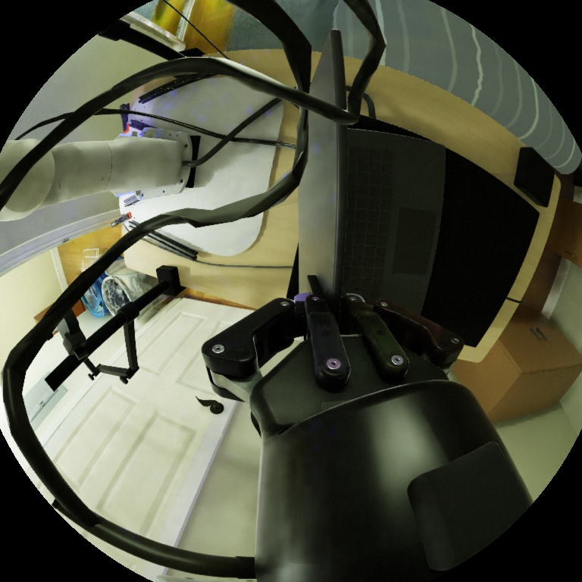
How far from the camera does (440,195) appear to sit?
27.3 cm

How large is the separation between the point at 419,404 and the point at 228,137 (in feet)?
1.515

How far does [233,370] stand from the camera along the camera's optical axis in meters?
0.080

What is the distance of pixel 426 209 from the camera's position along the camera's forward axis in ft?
0.944

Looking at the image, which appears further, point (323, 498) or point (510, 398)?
point (510, 398)

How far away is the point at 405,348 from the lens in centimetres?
9.0

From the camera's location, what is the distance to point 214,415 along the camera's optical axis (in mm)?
849

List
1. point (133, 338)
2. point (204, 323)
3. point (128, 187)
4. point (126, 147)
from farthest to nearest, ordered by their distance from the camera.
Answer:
point (204, 323), point (133, 338), point (128, 187), point (126, 147)

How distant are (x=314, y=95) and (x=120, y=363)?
1478 mm

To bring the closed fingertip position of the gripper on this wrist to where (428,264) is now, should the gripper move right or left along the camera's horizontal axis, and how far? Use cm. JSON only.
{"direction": "right", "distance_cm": 21.2}

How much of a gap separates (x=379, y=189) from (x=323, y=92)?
8.99 inches

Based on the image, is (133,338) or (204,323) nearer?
(133,338)

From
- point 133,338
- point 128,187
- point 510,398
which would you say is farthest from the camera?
point 510,398

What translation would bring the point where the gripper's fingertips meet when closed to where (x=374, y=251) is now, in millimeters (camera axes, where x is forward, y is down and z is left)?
(157, -60, -109)

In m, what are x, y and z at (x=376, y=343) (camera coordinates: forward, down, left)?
(0.084, 0.021, -0.035)

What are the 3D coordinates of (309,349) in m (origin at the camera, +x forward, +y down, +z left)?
(0.090, 0.025, -0.008)

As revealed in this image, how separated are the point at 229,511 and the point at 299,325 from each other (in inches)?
38.70

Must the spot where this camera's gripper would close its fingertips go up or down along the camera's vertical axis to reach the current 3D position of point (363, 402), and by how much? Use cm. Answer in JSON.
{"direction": "down", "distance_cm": 2.6}

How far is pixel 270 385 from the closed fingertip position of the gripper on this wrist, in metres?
0.111

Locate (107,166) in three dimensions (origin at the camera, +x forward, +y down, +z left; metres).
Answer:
(0.260, -0.228, 0.335)

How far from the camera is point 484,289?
0.334 metres

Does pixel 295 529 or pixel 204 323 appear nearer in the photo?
pixel 295 529

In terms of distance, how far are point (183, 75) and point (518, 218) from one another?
0.787m

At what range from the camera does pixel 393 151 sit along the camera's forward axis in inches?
10.08

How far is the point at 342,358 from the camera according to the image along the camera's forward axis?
0.076m

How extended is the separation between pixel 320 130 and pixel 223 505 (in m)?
1.100

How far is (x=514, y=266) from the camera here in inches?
11.56
